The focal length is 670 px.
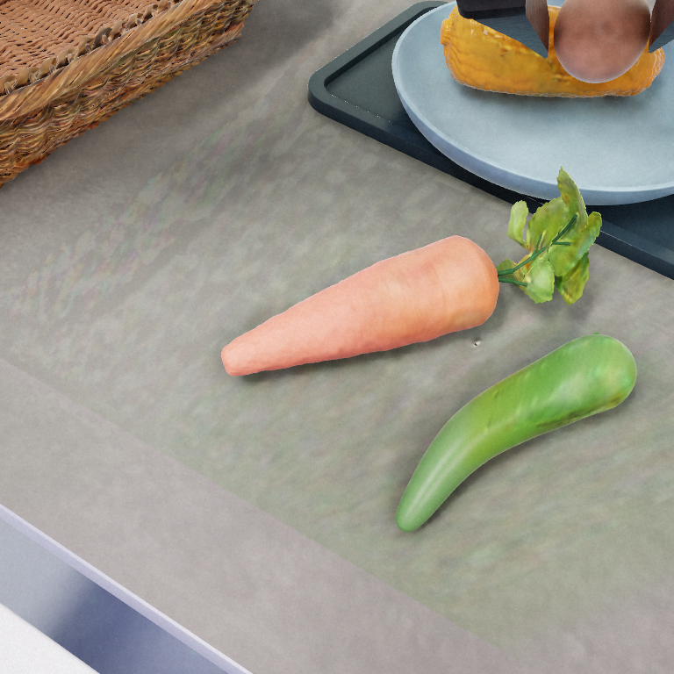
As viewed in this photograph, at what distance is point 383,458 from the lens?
276 millimetres

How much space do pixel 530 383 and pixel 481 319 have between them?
44mm

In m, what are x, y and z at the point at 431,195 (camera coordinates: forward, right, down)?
(0.376, 0.053, -0.079)

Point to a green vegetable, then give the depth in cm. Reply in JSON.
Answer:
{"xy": [592, 365], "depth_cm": 27.0}

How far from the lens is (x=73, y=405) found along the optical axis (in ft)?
0.932

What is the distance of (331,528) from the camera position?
25.7 cm

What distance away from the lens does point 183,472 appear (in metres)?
0.268

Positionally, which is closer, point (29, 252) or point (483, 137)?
point (29, 252)

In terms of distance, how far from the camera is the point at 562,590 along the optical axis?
24.7 centimetres

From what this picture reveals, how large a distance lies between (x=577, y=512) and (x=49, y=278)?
261 millimetres

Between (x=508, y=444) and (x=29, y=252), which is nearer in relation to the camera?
(x=508, y=444)

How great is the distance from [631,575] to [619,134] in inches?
10.26

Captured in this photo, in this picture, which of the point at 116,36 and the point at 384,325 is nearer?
the point at 384,325

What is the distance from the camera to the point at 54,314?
1.025ft

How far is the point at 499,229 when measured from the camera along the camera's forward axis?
36.2 cm

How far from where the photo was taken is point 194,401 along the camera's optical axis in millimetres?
288

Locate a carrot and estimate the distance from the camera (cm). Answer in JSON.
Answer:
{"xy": [437, 297], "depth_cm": 28.5}

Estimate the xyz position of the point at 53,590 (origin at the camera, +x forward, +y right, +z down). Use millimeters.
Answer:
(962, -405, 362)
